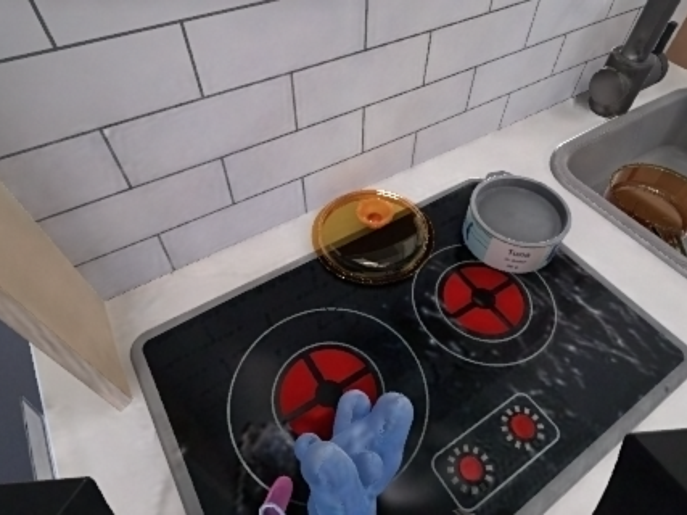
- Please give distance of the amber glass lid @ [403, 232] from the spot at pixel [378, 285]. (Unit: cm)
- 3.9 centimetres.
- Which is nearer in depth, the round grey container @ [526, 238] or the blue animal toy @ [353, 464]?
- The blue animal toy.
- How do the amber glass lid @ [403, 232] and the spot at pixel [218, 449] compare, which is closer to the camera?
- The spot at pixel [218, 449].
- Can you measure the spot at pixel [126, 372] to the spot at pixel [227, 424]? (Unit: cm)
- 7.0 centimetres.
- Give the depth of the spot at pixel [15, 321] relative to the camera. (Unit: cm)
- 16.3 centimetres.
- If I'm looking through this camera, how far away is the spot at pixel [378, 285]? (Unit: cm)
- 27.9 centimetres.
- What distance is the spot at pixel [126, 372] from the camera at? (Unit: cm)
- 25.0 centimetres.
